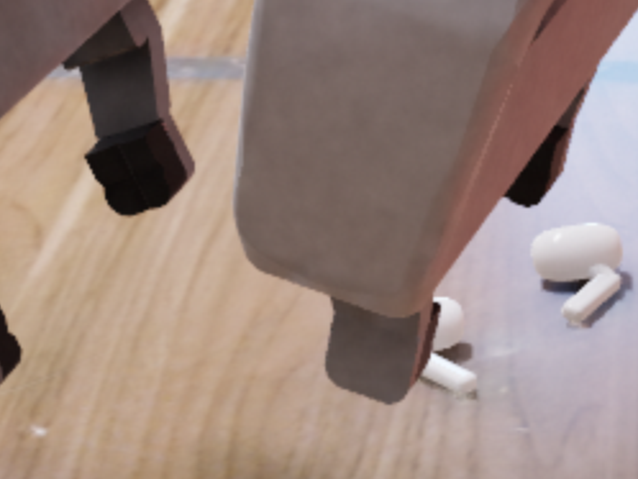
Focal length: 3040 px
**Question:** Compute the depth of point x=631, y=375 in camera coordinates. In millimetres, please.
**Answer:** about 827 mm

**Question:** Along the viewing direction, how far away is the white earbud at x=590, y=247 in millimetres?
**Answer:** about 869 mm

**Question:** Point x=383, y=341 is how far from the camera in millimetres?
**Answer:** about 598 mm

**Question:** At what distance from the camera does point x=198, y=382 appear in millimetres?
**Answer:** about 838 mm

